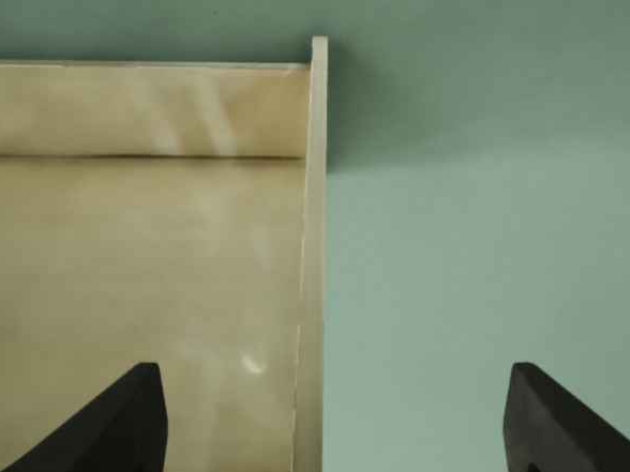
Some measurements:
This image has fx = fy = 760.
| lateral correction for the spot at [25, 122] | Left. |
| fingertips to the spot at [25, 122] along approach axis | 22 cm. |
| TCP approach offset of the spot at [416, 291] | 24 cm. |
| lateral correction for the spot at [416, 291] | Right. |
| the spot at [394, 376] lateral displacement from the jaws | 3 cm to the right. |
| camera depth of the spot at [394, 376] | 44 cm. |
